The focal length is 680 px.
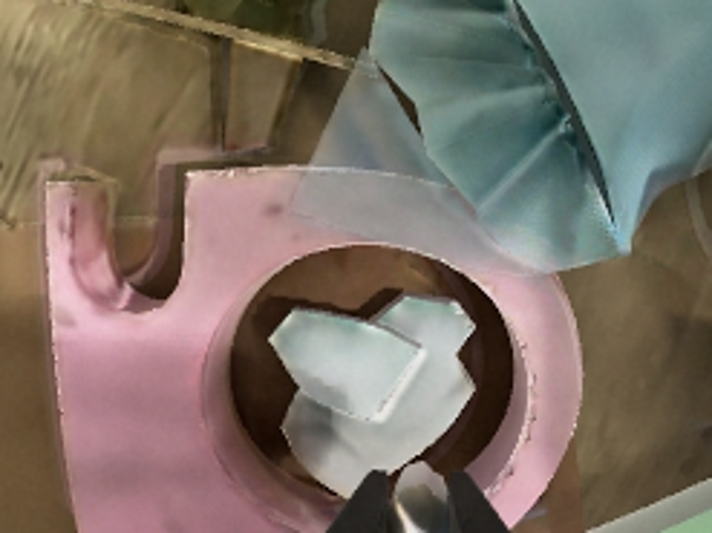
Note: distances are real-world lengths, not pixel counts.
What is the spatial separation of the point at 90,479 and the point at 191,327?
0.05 metres

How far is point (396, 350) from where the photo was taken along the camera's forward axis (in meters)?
0.14

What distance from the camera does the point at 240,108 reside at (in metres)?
0.15

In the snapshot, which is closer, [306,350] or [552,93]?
[552,93]

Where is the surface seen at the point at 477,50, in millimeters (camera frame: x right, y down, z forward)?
(23, -41, 124)

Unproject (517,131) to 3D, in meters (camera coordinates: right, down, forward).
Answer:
(0.030, -0.025, 0.124)

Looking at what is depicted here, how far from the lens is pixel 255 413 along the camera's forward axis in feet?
0.55

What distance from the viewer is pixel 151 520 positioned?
0.15 m

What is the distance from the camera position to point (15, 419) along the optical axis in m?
0.17

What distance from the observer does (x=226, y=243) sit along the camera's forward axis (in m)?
0.14

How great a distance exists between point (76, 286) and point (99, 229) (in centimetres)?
1.9

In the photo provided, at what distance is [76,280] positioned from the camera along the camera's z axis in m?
0.14

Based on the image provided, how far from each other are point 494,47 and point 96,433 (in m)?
0.12

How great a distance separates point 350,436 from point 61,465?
0.278 ft

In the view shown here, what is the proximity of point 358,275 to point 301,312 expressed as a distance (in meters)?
0.02

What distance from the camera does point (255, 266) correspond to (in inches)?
5.44

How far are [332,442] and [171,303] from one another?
0.05 meters

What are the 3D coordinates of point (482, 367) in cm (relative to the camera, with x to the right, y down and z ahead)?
(3.0, 2.4, 16.1)

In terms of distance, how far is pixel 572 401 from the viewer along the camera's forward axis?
0.443 feet
